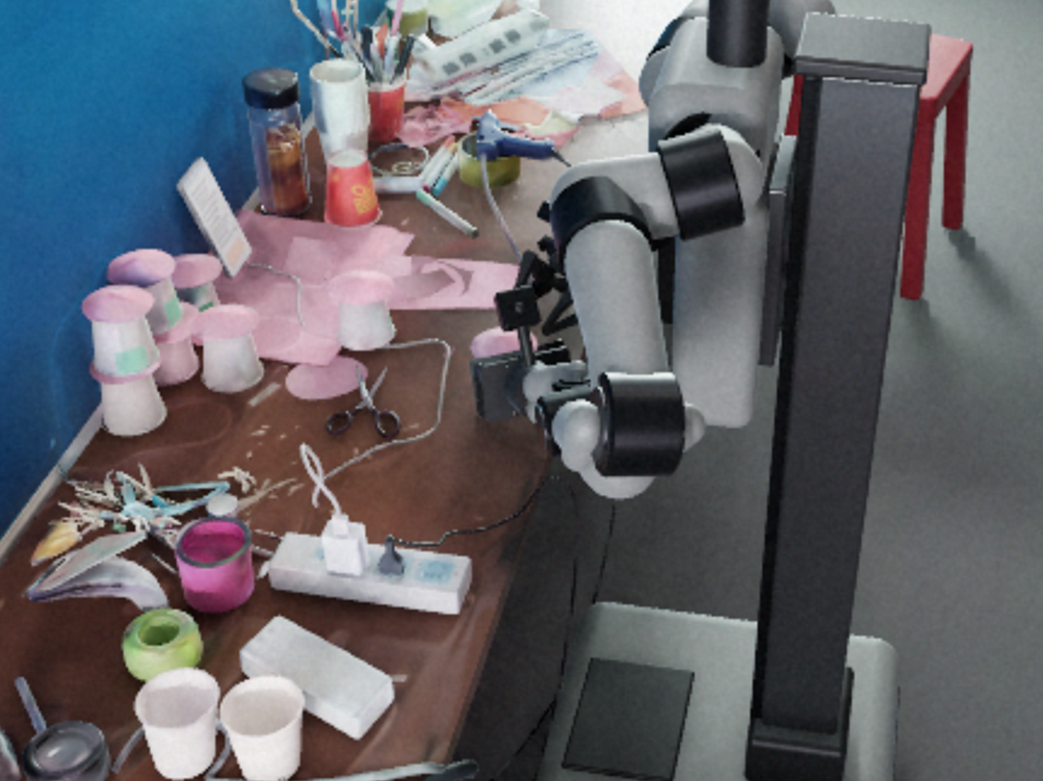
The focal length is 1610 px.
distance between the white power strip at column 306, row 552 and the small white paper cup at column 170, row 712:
0.22 metres
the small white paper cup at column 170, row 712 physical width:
0.06 metres
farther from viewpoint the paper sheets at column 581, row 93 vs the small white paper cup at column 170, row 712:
the paper sheets
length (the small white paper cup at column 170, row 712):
0.09 metres
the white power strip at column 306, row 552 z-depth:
1.61 metres
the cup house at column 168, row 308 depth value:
1.83 metres
